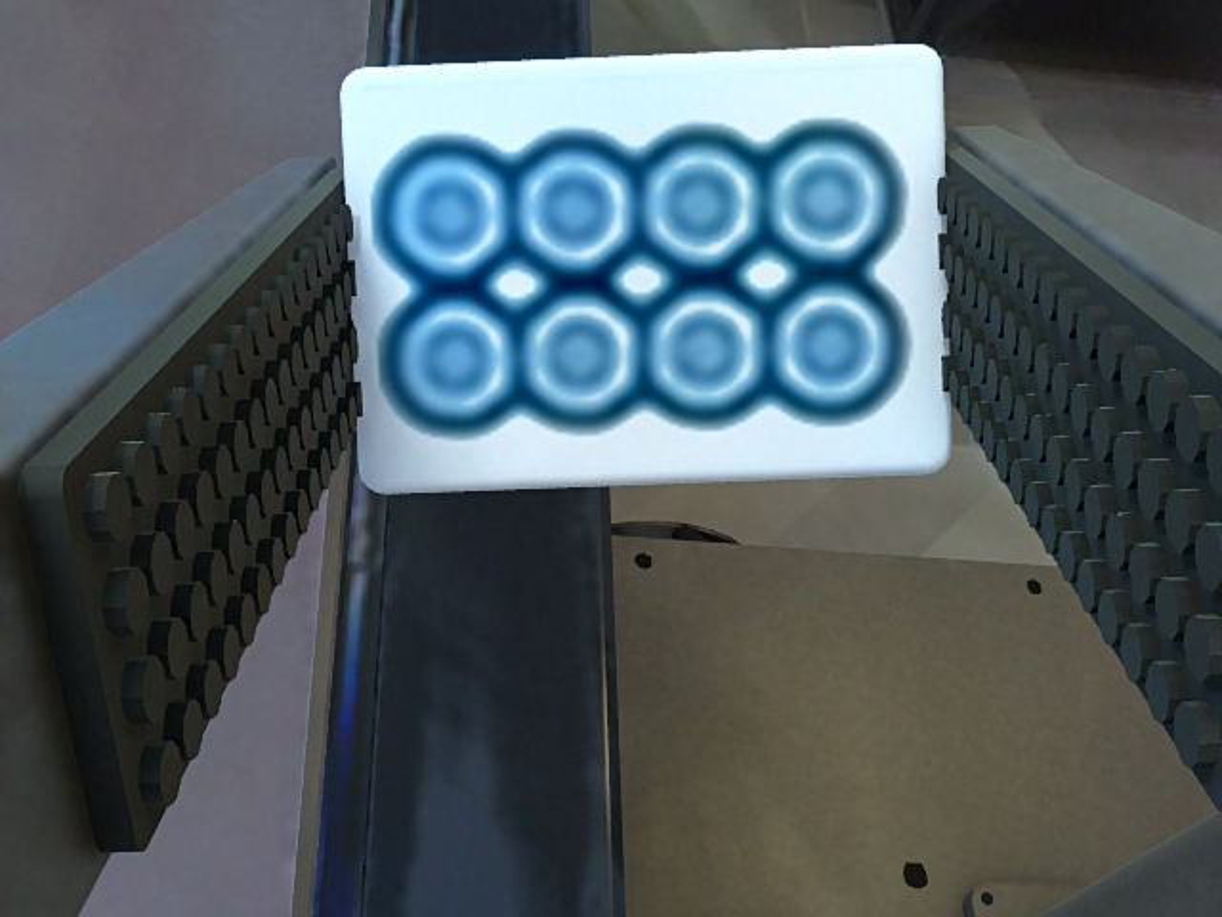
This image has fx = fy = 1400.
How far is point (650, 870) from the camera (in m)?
0.663
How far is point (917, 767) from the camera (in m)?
0.723
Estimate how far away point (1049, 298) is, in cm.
8.7
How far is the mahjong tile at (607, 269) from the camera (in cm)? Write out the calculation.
True size ≈ 5.0 cm
Opposite edges: (355, 279), (939, 258)
Size in the image = √((939 − 355)² + (279 − 258)²) = 584 px
Distance from the camera = focal length × true size ÷ size in the image = 1400 × 5.0 ÷ 584 = 12.0 cm
